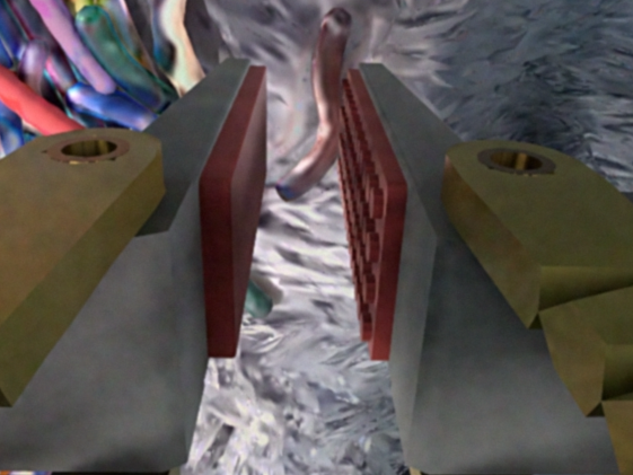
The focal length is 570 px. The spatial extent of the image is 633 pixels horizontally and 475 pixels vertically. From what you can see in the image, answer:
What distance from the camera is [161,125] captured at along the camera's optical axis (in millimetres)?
64

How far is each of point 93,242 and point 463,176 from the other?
25 mm

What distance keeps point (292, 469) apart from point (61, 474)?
168 mm

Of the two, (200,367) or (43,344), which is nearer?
(43,344)

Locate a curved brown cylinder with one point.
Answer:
(322, 155)

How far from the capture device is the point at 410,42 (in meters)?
0.135

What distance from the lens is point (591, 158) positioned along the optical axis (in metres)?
0.253

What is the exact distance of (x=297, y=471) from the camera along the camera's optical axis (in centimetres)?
20.7

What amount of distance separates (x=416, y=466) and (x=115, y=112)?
111 mm

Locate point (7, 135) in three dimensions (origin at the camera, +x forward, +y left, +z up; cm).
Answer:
(13.8, 7.6, 2.5)

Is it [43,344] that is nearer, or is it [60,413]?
[43,344]

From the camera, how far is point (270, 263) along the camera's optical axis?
165 millimetres

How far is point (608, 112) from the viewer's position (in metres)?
0.238

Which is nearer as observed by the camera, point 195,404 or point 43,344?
point 43,344

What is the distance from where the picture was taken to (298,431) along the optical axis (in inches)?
7.96

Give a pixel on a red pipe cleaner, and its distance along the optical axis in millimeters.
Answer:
(50, 122), 128 millimeters

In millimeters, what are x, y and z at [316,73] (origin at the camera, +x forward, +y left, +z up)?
(132, 0, 39)

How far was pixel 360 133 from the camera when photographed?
73 mm
